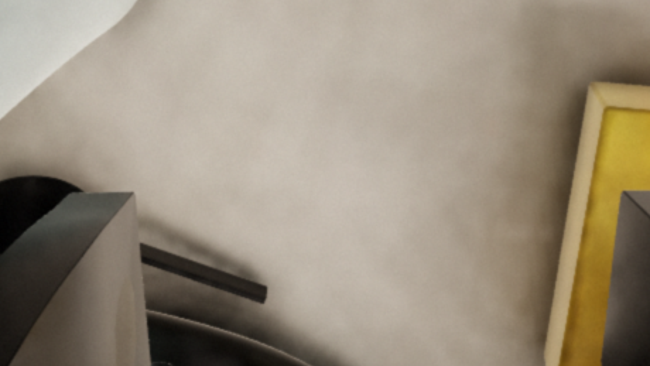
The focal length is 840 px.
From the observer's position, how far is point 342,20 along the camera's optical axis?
223 millimetres

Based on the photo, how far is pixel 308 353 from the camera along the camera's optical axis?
0.26 metres

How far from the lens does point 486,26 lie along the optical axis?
21.8 cm

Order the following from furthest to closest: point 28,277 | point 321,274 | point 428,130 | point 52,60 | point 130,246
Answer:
point 321,274 > point 428,130 > point 52,60 > point 130,246 > point 28,277

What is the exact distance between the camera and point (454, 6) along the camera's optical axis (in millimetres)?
217

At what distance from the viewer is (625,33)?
0.21m

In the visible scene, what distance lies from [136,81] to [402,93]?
0.07 meters

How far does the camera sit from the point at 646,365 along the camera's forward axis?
3.19 inches

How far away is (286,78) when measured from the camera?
231mm

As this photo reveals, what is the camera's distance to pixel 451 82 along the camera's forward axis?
224mm

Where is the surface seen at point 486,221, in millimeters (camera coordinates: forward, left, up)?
(235, -45, -11)

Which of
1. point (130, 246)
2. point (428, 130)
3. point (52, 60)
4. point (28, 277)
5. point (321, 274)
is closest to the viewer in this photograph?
point (28, 277)

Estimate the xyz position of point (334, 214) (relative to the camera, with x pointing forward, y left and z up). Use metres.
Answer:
(0.242, -0.003, -0.009)

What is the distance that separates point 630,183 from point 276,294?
0.359 feet

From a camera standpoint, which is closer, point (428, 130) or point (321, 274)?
point (428, 130)

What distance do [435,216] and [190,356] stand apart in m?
0.08

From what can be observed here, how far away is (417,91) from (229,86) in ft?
0.17

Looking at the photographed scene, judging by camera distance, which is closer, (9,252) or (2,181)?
(9,252)

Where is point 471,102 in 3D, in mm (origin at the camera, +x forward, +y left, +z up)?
(225, -39, 22)

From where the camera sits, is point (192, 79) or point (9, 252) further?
point (192, 79)

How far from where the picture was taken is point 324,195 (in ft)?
0.79

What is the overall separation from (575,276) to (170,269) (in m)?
0.11

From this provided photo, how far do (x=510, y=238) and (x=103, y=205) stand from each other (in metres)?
0.17
